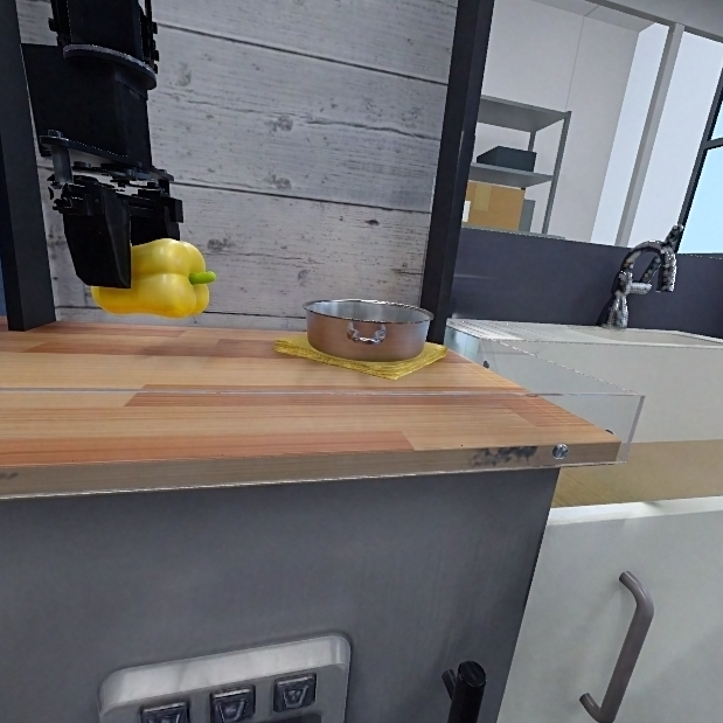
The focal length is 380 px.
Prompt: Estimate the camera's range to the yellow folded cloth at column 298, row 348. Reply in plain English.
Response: 11.2 inches.

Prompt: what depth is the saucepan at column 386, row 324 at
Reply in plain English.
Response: About 9.8 inches from the camera.

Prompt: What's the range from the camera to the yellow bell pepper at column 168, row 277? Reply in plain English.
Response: 8.5 inches or so.

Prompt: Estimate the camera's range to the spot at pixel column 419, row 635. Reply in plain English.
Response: I'd say 8.1 inches.

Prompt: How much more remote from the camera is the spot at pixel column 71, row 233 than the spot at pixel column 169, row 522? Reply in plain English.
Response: Close to 1.5 inches.

